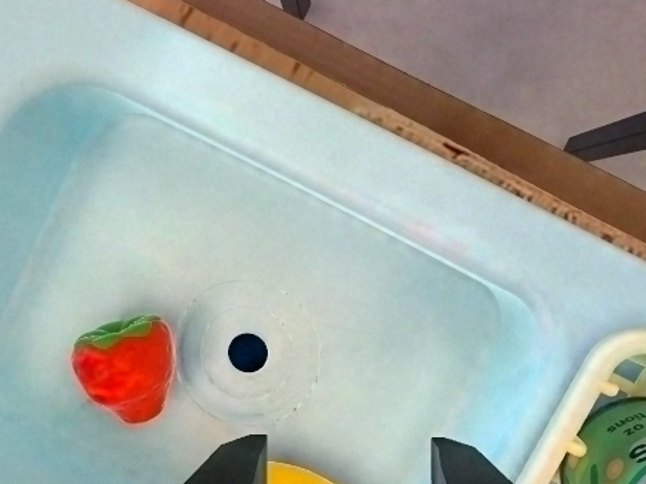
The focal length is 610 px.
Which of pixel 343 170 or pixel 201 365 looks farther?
pixel 201 365

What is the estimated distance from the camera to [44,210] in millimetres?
267

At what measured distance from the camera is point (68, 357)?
0.912 feet

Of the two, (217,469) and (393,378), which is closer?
(217,469)

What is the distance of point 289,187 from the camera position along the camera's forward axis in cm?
26.9

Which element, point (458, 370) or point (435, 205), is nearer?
point (435, 205)

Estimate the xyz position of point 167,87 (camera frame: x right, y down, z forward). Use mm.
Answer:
(-52, -52, 212)

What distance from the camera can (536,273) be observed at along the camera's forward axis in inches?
8.25

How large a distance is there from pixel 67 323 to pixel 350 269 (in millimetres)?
129

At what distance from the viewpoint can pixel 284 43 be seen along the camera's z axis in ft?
1.00

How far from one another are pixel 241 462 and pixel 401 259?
0.13m

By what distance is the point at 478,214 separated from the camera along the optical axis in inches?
8.25

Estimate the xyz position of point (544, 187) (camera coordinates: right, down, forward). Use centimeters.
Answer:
(11.0, -2.7, 30.2)

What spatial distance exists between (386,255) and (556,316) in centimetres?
8.2

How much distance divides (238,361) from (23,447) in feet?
0.32

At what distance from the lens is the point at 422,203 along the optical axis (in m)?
0.21

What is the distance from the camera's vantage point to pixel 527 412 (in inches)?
8.48
